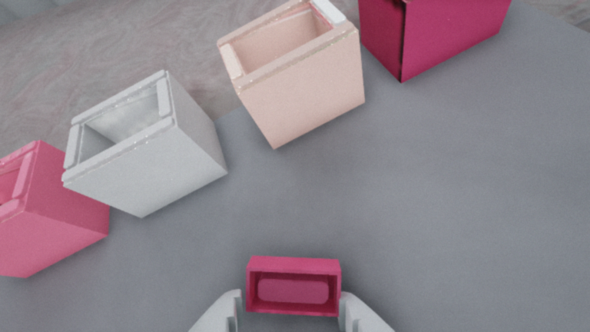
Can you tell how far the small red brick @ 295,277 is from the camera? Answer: I'd estimate 3.6 inches.
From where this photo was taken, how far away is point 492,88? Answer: It's 5.3 inches away.
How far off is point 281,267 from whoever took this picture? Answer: 3.5 inches or so.
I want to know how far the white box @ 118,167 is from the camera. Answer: It's roughly 4.9 inches from the lens.
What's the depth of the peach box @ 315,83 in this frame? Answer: It's about 5.1 inches away.
